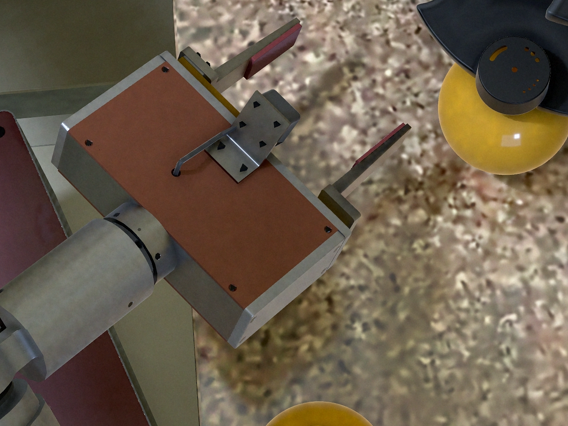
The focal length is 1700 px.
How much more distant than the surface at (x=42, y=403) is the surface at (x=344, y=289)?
167 millimetres

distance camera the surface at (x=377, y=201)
1057 millimetres

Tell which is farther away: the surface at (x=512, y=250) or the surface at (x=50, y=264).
the surface at (x=512, y=250)

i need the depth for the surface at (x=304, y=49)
1090 millimetres

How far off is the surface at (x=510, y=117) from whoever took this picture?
981 millimetres

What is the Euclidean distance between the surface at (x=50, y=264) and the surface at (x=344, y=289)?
220 millimetres

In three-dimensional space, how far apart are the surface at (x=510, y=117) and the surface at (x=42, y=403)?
317 millimetres

